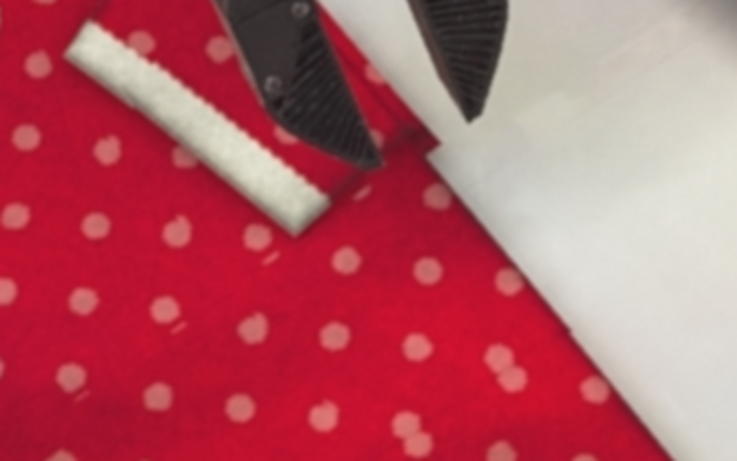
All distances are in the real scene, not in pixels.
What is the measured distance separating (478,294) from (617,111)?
3.13 inches

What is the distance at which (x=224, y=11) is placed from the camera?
2.858ft

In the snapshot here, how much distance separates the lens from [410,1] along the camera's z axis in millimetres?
903

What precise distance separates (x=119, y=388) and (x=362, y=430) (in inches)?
2.96

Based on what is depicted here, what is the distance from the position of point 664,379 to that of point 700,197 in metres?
0.062

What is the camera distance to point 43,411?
947mm

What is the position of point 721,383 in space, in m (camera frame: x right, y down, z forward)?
(0.108, 0.047, 0.958)

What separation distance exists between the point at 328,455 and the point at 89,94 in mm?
143

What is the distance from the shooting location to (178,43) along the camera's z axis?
3.252 ft

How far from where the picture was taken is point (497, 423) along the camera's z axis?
3.107 feet

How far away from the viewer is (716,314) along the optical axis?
967mm

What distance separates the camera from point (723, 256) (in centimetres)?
97.5

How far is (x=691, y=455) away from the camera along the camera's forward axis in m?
0.949

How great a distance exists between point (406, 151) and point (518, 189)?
3.7 centimetres

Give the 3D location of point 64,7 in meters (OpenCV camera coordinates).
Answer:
(-0.098, -0.072, 1.000)

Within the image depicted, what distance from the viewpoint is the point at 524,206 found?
0.981 m

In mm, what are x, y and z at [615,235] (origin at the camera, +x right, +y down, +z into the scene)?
(77, 2, 977)

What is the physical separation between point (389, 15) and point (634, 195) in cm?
9.9
